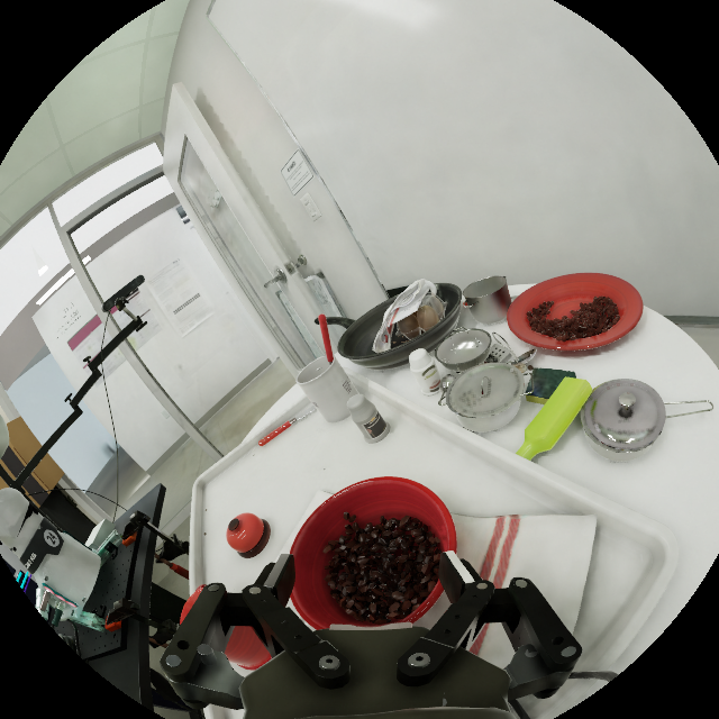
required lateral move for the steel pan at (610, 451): right
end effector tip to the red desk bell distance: 26 centimetres
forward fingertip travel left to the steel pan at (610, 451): 3 centimetres
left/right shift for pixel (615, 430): right 24 centimetres
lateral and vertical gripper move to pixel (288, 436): left 15 centimetres, up 2 centimetres
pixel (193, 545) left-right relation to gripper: left
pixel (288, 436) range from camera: 54 centimetres
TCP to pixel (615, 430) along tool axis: 3 centimetres
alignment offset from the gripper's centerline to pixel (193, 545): left 28 centimetres, down 16 centimetres
